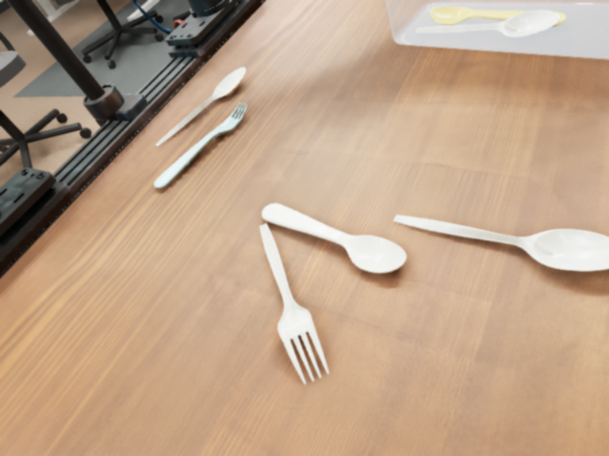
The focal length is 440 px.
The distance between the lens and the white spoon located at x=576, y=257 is 30.7 centimeters.
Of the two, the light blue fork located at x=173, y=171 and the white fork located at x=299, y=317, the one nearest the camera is the white fork.
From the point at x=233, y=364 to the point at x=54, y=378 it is 17.1 centimeters.
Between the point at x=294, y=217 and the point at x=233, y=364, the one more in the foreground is the point at x=233, y=364.
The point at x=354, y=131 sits 48.0 centimeters from the camera.
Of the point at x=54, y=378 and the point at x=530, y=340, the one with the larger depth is the point at x=54, y=378.
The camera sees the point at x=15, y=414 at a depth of 36.8 centimeters.
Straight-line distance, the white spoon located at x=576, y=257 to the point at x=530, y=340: 7.3 centimeters.
